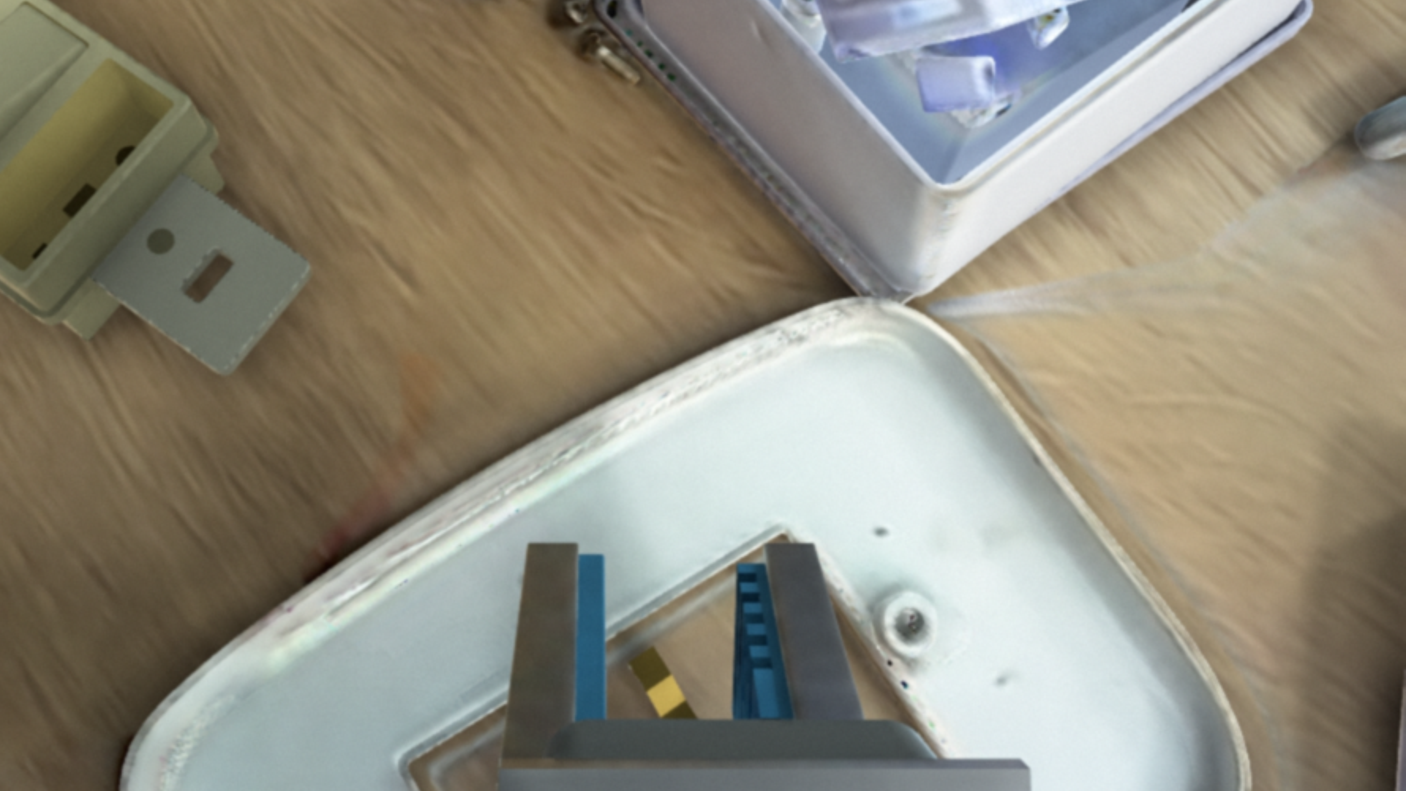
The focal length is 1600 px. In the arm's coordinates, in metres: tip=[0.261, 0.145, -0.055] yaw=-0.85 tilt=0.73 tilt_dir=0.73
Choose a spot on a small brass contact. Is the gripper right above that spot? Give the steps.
Small brass contact: at (667, 692)
Going straight down, the gripper lands at: (662, 660)
Offset right in the picture ≈ 0.000 m
Offset up in the picture ≈ -0.004 m
Picture right, in the arm's axes = (cos(yaw), sin(yaw)) = (cos(-0.85), sin(-0.85)) = (0.660, -0.751)
Picture up, in the arm's axes = (-sin(yaw), cos(yaw)) = (0.751, 0.660)
Move = offset right * picture right + offset up * picture up = 0.000 * (0.660, -0.751) + (-0.004) * (0.751, 0.660) = (-0.003, -0.003) m
Target = tip + move = (0.261, 0.145) + (-0.003, -0.003) = (0.258, 0.142) m
Distance to move = sqrt((-0.003)^2 + (-0.003)^2) = 0.004 m
Lined up (within 0.02 m)? 0.004 < 0.02, so yes
